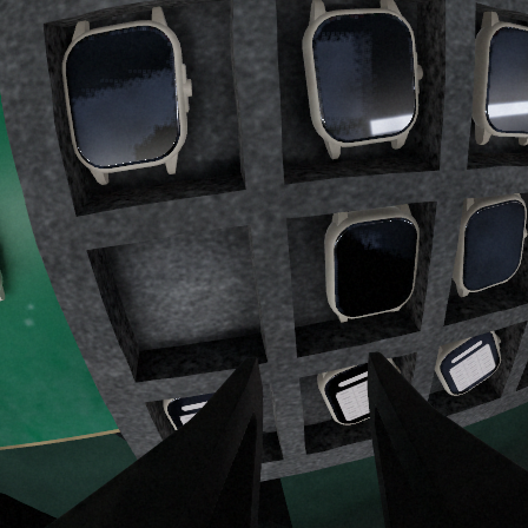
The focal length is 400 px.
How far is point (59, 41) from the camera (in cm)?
9.5
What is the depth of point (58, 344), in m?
0.210
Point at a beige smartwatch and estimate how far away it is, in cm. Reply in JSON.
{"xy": [367, 283], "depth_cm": 16.2}
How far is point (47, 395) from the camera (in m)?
0.225
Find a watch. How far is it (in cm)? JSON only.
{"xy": [507, 63], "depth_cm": 13.1}
